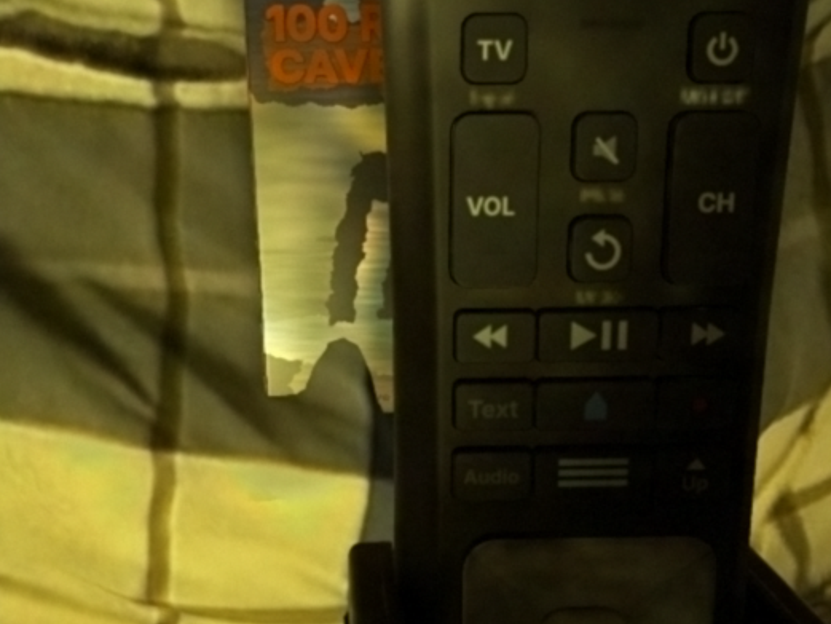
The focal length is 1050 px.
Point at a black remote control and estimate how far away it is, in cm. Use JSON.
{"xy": [543, 283], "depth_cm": 12.9}
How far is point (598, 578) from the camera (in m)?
0.136
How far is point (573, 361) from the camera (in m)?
0.129
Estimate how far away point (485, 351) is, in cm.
12.8
